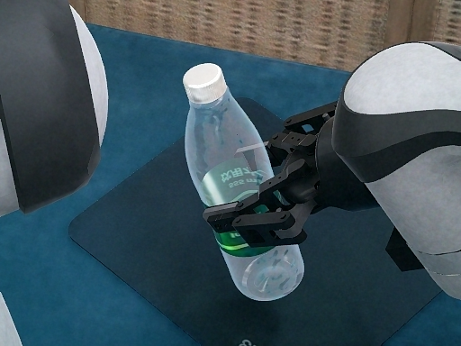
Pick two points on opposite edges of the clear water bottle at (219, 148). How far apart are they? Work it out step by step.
Real size ≈ 6.0 cm
Opposite edges: (187, 161), (258, 134)
Apparent size = √((258 − 187)² + (161 − 134)²) = 76 px
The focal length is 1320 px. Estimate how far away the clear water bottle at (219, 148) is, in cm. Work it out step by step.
Distance from the camera = focal length × real size / apparent size = 1320 × 6.0 / 76 = 104.2 cm
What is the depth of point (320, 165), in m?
0.976
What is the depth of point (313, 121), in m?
1.067
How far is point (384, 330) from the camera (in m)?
1.174
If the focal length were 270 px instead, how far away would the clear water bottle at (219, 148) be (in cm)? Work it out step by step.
Distance from the camera = focal length × real size / apparent size = 270 × 6.0 / 76 = 21.3 cm
